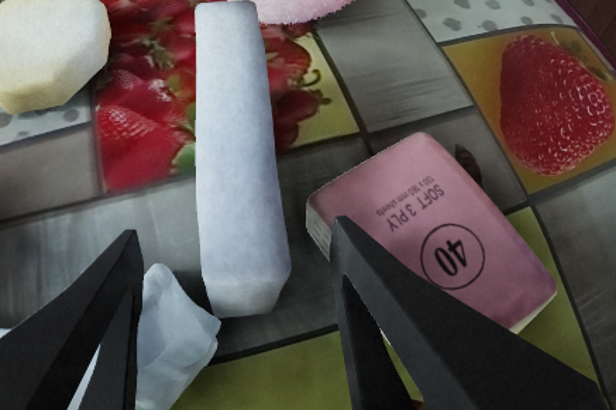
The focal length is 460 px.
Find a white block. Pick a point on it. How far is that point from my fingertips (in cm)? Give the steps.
Where the fingertips would meet: at (234, 242), depth ≈ 11.6 cm
White block: at (245, 266), depth ≈ 10.1 cm
Forward = object depth − fingertip depth = 10.1 − 11.6 = -1.5 cm
Right of the fingertips ≈ 0.3 cm
Down from the fingertips ≈ 0.3 cm
Straight-line distance = √(forward² + right² + down²) = √((-1.5)² + 0.3² + 0.3²) = 1.6 cm
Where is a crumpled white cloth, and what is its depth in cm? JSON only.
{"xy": [162, 337], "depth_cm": 10.6}
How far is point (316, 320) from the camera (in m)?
0.14
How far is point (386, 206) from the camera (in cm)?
13.5
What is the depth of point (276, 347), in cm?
13.9
